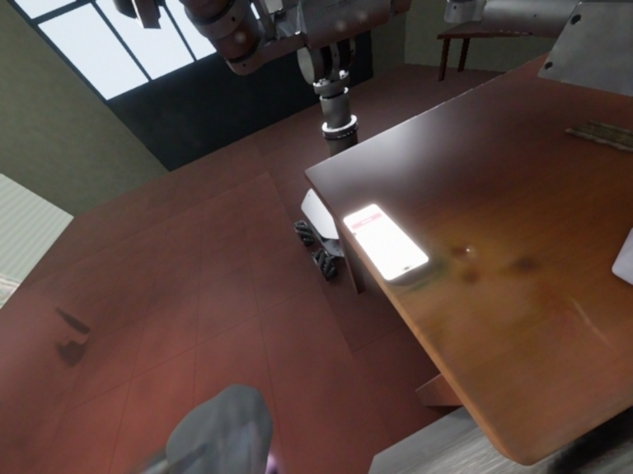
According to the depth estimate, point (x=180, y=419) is 95 centimeters from the camera.
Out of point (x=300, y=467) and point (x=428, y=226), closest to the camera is point (x=428, y=226).
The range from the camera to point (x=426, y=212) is 36 centimeters.
